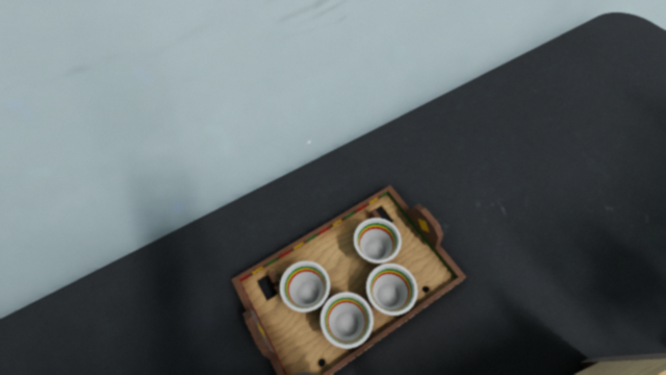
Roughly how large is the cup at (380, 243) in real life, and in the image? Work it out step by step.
Actual span ≈ 3.9 cm
Endpoints: (361, 223), (394, 257)
Span in pixels = √((394 − 361)² + (257 − 223)²) = 47 px
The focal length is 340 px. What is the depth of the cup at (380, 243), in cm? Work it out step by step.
Depth = focal length × actual span ÷ span in pixels = 340 × 3.9 ÷ 47 = 28.2 cm
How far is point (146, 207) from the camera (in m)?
0.317
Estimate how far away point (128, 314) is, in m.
0.299
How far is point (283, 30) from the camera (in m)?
0.250
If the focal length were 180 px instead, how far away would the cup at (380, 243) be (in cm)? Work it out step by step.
Depth = focal length × actual span ÷ span in pixels = 180 × 3.9 ÷ 47 = 14.9 cm
